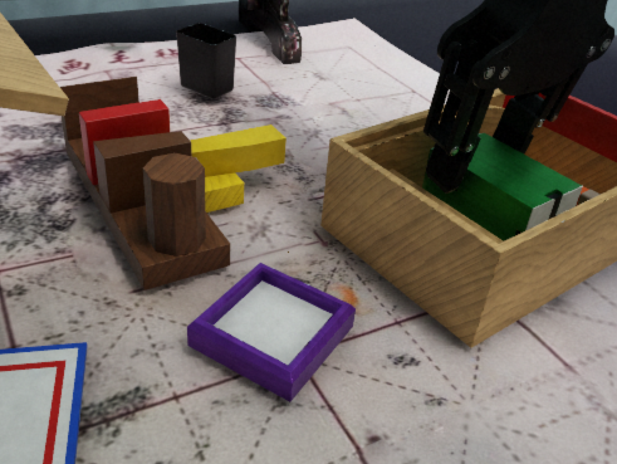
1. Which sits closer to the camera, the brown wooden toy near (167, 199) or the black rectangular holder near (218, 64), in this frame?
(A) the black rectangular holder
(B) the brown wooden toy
(B) the brown wooden toy
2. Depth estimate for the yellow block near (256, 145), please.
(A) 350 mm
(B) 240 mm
(A) 350 mm
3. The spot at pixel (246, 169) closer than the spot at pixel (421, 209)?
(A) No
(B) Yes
(A) No
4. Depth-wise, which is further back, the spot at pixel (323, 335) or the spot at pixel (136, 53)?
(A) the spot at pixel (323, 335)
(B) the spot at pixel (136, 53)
(B) the spot at pixel (136, 53)
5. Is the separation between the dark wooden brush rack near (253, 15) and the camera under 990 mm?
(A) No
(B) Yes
(B) Yes
